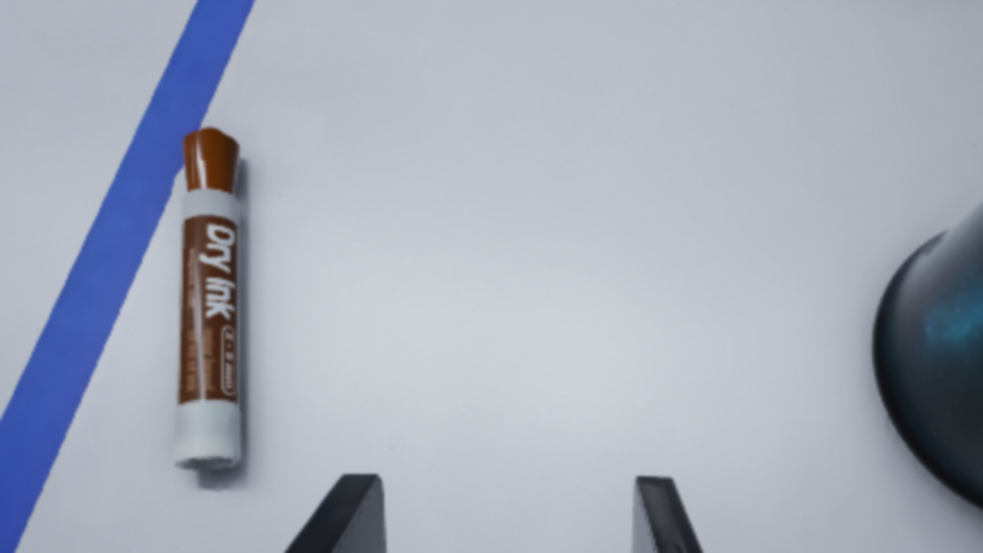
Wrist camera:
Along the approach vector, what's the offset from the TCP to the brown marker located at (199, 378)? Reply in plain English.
Measured along the approach axis, the fingertips are short of the brown marker located at (199, 378) by 8.8 centimetres.

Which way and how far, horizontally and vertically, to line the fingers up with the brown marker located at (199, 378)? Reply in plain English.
Aligning the claw with the brown marker located at (199, 378) in the end effector's frame takes 9.9 centimetres left and 0.4 centimetres up.

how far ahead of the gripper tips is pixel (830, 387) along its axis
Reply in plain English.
To be level with pixel (830, 387), the gripper must still advance 9.8 centimetres.

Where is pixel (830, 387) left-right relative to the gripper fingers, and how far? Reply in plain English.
The sideways correction needed to align the end effector with pixel (830, 387) is 9.6 centimetres right.

